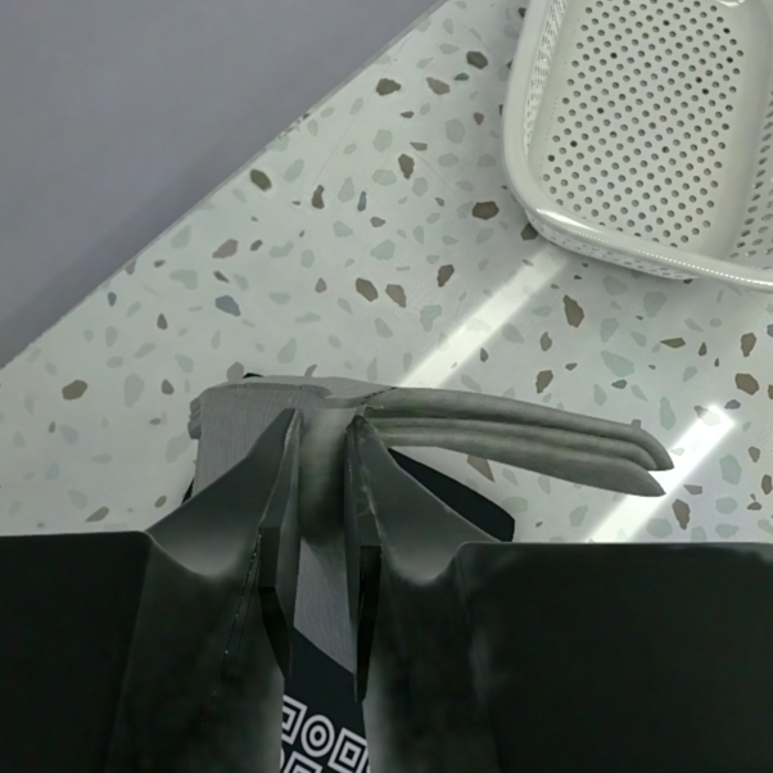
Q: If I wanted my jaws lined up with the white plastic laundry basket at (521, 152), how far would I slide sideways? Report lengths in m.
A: right by 0.114
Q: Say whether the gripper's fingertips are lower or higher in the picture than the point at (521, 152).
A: lower
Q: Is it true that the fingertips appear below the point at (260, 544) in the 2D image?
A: no
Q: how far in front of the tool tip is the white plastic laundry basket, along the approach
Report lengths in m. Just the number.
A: 0.268
